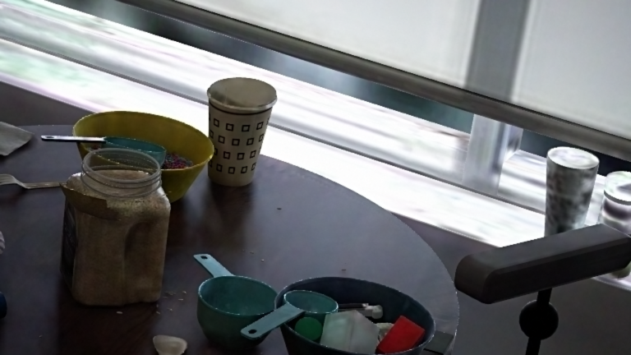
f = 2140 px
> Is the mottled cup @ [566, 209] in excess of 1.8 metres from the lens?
yes
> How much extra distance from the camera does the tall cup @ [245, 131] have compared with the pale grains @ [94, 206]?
0.37 metres
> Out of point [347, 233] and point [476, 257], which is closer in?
point [476, 257]
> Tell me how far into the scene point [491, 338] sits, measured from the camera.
3.18 metres
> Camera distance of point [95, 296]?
2.35 metres
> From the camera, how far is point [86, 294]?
2.35 metres
